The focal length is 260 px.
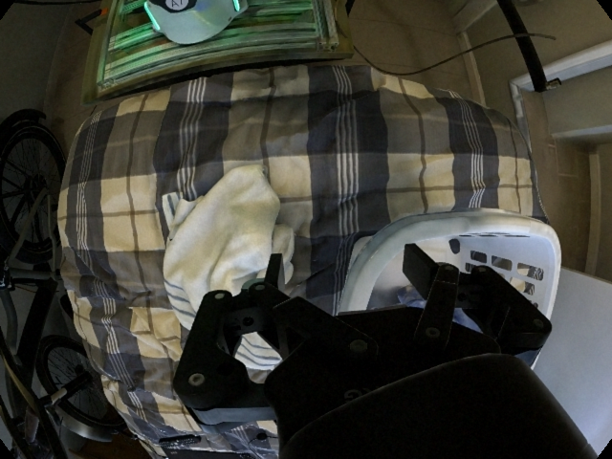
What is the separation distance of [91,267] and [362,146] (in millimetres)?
629

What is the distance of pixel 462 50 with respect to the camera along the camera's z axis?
1090 millimetres

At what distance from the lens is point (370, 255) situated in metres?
0.246

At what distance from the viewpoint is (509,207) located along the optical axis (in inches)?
18.88

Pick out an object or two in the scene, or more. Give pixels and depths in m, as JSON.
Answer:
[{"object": "bike", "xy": [48, 282], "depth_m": 0.771}]

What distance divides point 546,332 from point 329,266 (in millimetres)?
440

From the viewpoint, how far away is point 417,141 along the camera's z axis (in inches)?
17.56

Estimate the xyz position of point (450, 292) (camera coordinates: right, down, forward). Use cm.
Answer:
(5.9, 2.5, 9.0)

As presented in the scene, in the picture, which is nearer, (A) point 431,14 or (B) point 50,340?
(B) point 50,340

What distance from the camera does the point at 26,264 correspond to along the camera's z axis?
815 mm

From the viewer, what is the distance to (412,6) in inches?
41.14

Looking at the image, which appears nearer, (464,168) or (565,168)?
(464,168)

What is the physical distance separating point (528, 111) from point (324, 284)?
1.269 metres

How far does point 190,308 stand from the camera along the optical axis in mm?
470

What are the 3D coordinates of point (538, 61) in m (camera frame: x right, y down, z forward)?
(0.391, -0.282, 0.231)

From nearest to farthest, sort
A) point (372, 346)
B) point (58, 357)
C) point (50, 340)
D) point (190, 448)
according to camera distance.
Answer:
1. point (372, 346)
2. point (190, 448)
3. point (50, 340)
4. point (58, 357)

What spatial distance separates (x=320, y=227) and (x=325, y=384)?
40.7 cm

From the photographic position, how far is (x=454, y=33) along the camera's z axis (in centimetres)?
108.2
